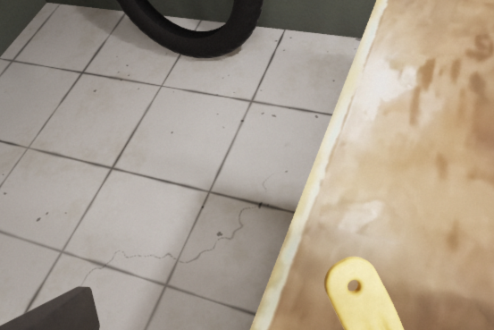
(1) Is the spot at (453, 143) less than 16 centimeters from the gripper's fingertips? Write 1 for yes and 0 for no.
Solution: 0
